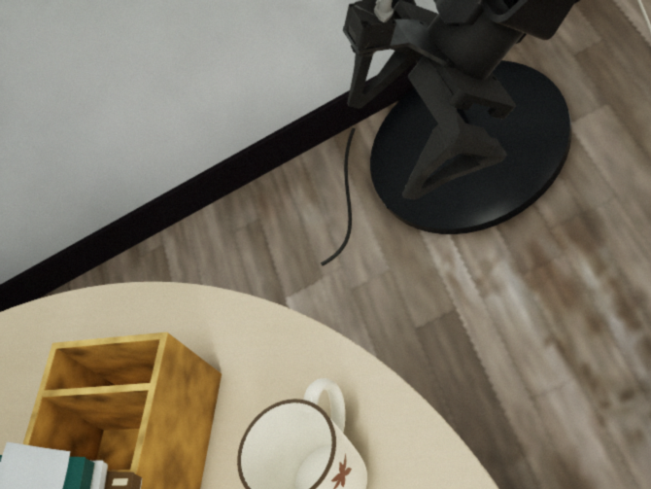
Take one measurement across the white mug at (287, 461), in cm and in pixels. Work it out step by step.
Actual size ≈ 8.4 cm
Edge pixels: (240, 477), (350, 442)
Size in pixels = sqrt((350 - 240)^2 + (477 - 442)^2) = 115 px
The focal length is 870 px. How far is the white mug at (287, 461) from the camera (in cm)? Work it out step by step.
Depth = focal length * actual size / size in pixels = 870 * 8.4 / 115 = 63.5 cm
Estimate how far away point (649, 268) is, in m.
1.49
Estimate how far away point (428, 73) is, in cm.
61.7
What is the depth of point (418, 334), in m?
1.60
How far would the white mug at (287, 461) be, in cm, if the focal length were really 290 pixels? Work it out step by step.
Depth = focal length * actual size / size in pixels = 290 * 8.4 / 115 = 21.2 cm
